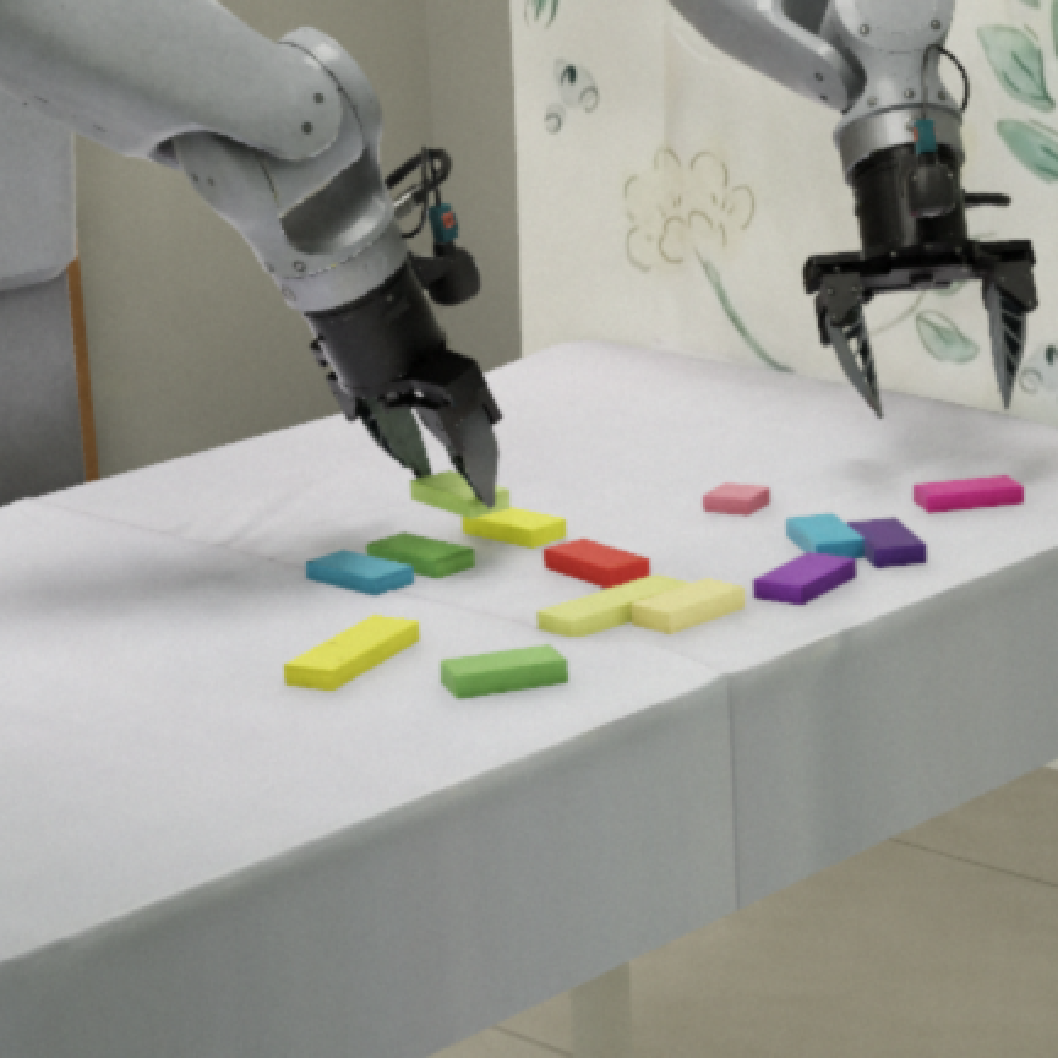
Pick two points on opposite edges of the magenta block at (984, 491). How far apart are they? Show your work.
Physical size ≈ 6.6 cm
Edge pixels: (914, 499), (1023, 488)
Apparent size = √((1023 − 914)² + (499 − 488)²) = 110 px
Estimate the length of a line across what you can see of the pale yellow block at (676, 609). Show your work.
Physical size ≈ 6.6 cm
Edge pixels: (634, 624), (744, 587)
Apparent size = √((744 − 634)² + (624 − 587)²) = 116 px
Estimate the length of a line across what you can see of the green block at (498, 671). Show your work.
Physical size ≈ 6.6 cm
Edge pixels: (441, 680), (567, 662)
Apparent size = √((567 − 441)² + (680 − 662)²) = 127 px
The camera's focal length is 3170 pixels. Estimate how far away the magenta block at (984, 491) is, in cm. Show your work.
Distance = focal length × physical size ÷ apparent size = 3170 × 6.6 ÷ 110 = 190.2 cm
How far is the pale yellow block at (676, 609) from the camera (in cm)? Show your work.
Distance = focal length × physical size ÷ apparent size = 3170 × 6.6 ÷ 116 = 180.4 cm
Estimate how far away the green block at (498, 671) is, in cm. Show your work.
Distance = focal length × physical size ÷ apparent size = 3170 × 6.6 ÷ 127 = 164.7 cm
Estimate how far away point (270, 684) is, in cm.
165.3
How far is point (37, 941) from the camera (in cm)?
133.7
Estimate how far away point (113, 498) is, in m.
2.04
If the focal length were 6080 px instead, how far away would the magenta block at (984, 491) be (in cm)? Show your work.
Distance = focal length × physical size ÷ apparent size = 6080 × 6.6 ÷ 110 = 364.8 cm
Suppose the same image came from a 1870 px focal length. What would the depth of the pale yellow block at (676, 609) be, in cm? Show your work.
Distance = focal length × physical size ÷ apparent size = 1870 × 6.6 ÷ 116 = 106.4 cm
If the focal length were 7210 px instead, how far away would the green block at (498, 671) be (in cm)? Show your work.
Distance = focal length × physical size ÷ apparent size = 7210 × 6.6 ÷ 127 = 374.7 cm
